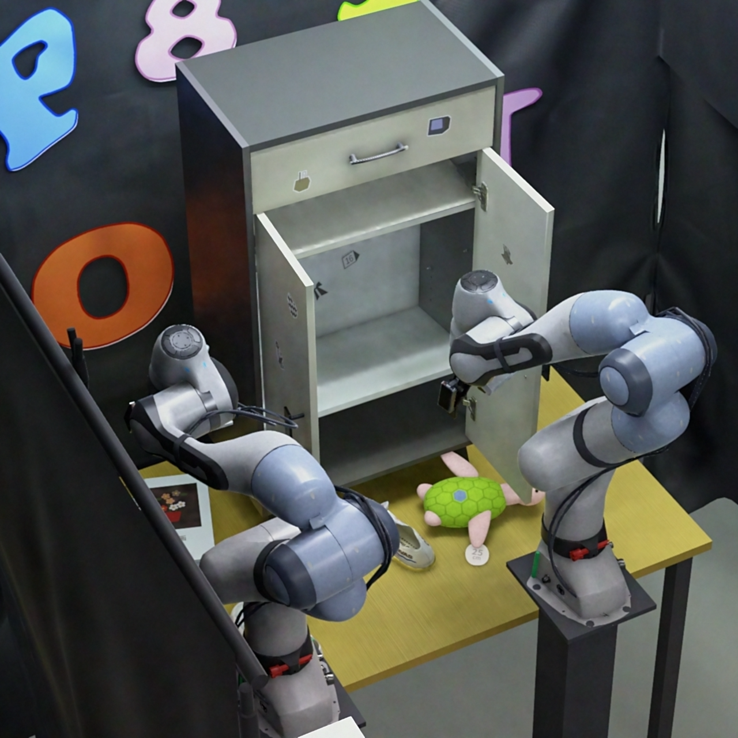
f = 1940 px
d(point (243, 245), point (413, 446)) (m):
0.8
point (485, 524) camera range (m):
4.1
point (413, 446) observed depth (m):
4.2
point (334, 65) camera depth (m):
3.7
